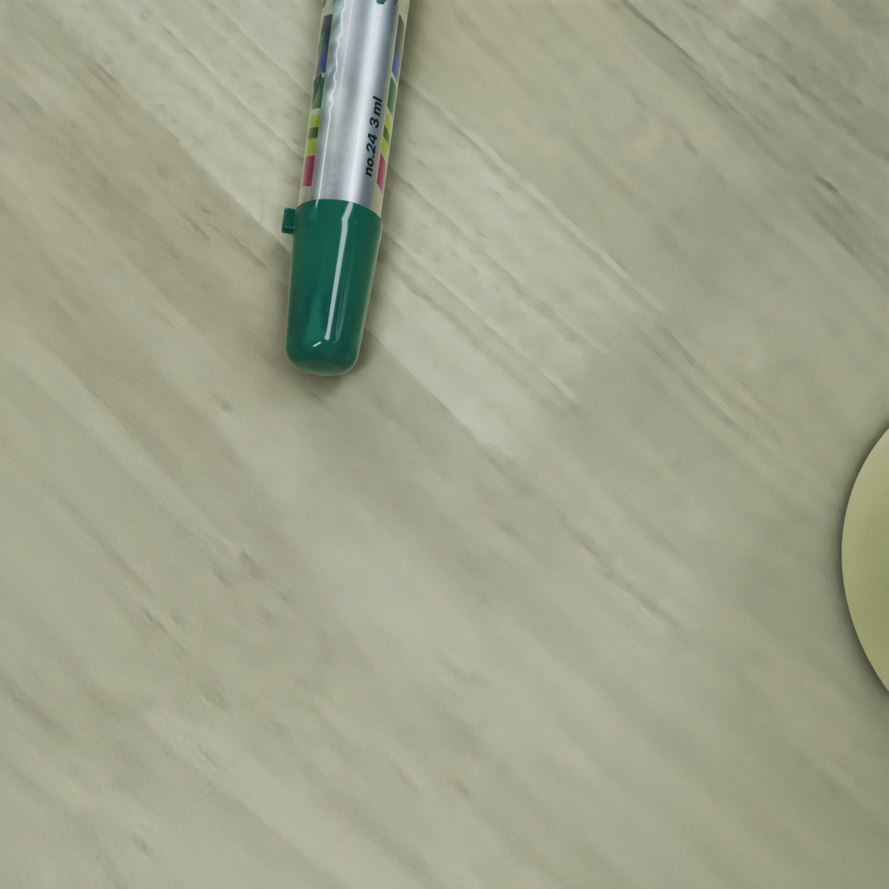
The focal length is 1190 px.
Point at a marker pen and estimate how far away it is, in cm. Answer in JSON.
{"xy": [346, 155], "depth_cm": 24.4}
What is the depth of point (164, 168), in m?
0.260
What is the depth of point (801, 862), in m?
0.231
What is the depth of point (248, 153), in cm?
26.3
